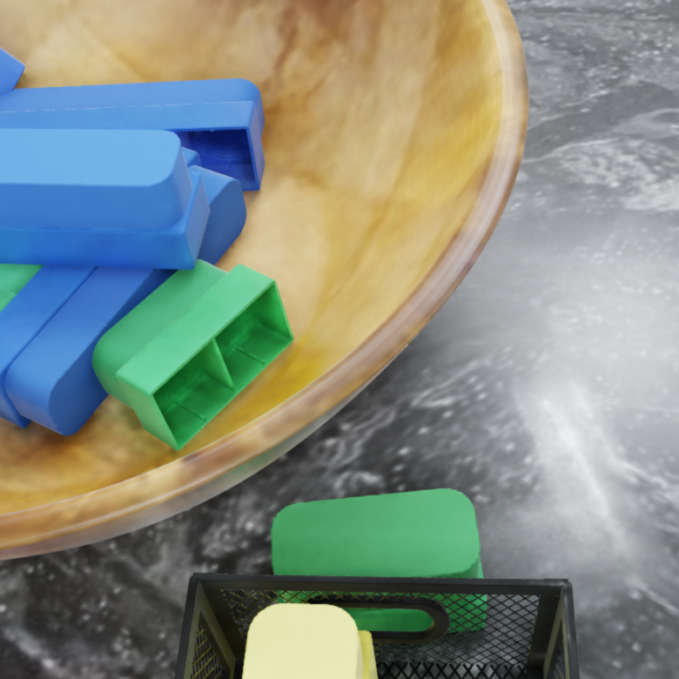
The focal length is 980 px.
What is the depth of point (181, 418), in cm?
35.6
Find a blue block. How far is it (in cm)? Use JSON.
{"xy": [10, 372], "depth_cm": 34.2}
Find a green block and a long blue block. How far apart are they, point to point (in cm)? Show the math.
Green block: pixel (206, 336), depth ≈ 33.5 cm
Long blue block: pixel (142, 225), depth ≈ 34.3 cm
Difference across the image ≈ 4.6 cm
Depth difference = 34.3 - 33.5 = 0.8 cm
Distance = sqrt(difference across the image^2 + depth difference^2) = sqrt(4.6^2 + 0.8^2) = 4.7 cm
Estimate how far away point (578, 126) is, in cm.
42.9
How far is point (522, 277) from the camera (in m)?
0.385
